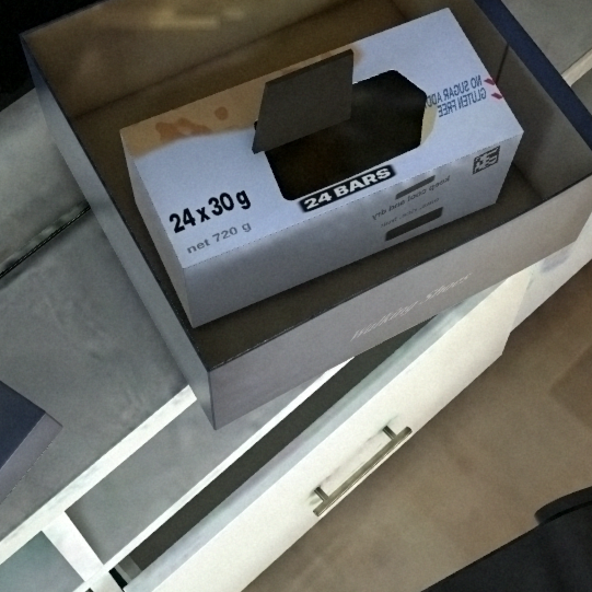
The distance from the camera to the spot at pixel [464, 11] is 32 in.
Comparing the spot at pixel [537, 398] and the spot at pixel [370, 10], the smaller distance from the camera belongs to the spot at pixel [370, 10].
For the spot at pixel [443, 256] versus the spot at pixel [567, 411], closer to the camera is the spot at pixel [443, 256].
